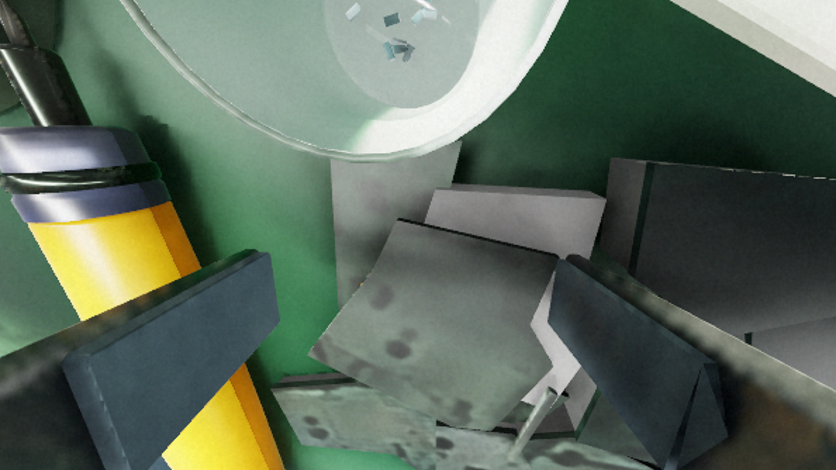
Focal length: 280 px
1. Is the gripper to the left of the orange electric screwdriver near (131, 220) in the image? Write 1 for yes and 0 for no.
0
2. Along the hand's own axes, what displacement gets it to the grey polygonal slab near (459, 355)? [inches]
The hand-frame displacement from the fingertips to the grey polygonal slab near (459, 355) is 0.6 in right, 1.3 in down and 0.5 in forward.
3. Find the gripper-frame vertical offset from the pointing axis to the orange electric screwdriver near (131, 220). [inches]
The up/down offset of the orange electric screwdriver near (131, 220) from the tool axis, in gripper coordinates, is 0.7 in up.
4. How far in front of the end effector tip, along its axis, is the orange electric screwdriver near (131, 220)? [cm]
About 1.2 cm.
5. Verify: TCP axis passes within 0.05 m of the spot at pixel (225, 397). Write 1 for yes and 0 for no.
0
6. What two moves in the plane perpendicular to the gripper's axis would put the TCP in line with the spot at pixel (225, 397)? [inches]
In the gripper's frame, pointing the fingers straight at the spot at pixel (225, 397) calls for a shift of 3.1 in left and 2.2 in down.
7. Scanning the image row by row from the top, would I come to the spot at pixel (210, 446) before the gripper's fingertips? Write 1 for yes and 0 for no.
0.
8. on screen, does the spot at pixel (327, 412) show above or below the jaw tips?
In the image, the spot at pixel (327, 412) is below the jaw tips.
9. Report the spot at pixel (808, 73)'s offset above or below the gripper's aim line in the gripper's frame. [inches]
The up/down move of the end effector in its own frame that lines it up with the spot at pixel (808, 73) is 2.2 in up.
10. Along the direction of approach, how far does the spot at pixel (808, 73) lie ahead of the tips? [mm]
5 mm along the approach axis.
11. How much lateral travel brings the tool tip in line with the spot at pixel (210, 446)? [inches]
Roughly 3.3 in left for the spot at pixel (210, 446).
